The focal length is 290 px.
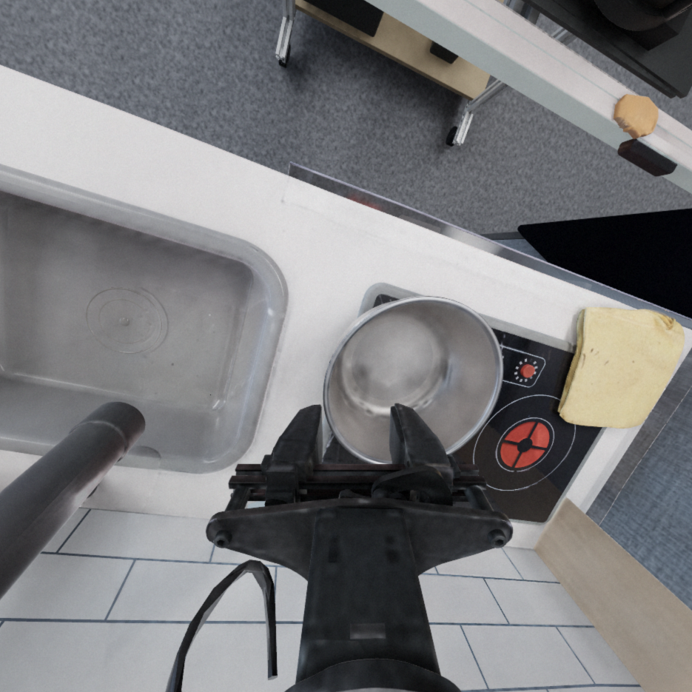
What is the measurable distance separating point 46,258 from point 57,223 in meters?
0.03

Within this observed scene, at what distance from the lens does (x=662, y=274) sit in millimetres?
383

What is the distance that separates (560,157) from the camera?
2.743 feet

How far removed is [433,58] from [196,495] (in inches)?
35.72

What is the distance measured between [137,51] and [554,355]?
0.96 metres

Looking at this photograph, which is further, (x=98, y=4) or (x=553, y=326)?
(x=98, y=4)

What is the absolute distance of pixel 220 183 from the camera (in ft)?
0.59

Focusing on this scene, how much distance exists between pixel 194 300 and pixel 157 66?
2.414 ft

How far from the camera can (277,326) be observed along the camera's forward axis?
0.678ft

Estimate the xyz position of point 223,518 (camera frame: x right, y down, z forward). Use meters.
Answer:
(-0.040, 0.056, 0.097)

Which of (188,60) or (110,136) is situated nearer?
(110,136)

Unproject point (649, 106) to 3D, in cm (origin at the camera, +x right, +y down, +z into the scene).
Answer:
(20.7, -16.4, 19.9)

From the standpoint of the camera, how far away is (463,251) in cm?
21.7

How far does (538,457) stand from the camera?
0.956 ft

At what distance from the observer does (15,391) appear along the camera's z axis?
238mm

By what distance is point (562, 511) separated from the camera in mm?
318

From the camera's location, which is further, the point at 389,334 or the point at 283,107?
the point at 283,107
